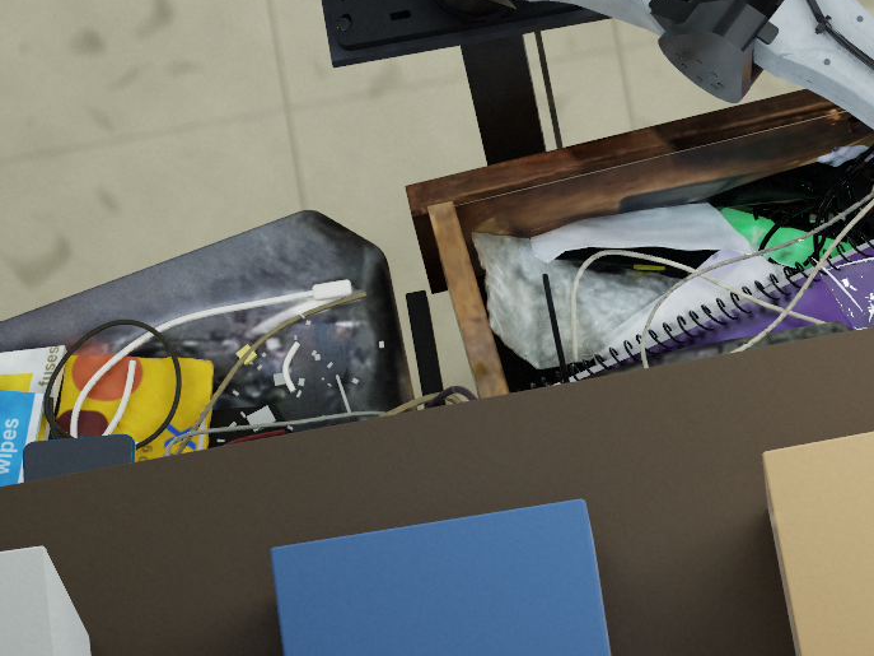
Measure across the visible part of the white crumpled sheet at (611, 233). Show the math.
True size ≈ 13.8 cm
Endpoints: (530, 237), (733, 228)
Size in pixels = √((733 - 530)² + (237 - 228)²) = 203 px
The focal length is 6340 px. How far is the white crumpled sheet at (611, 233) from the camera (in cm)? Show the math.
Depth = focal length × true size / size in pixels = 6340 × 13.8 / 203 = 431.0 cm
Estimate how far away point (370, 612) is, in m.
3.374
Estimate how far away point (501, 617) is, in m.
3.371
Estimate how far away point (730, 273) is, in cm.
429.0
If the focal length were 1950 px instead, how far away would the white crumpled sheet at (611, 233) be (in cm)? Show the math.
Depth = focal length × true size / size in pixels = 1950 × 13.8 / 203 = 132.6 cm
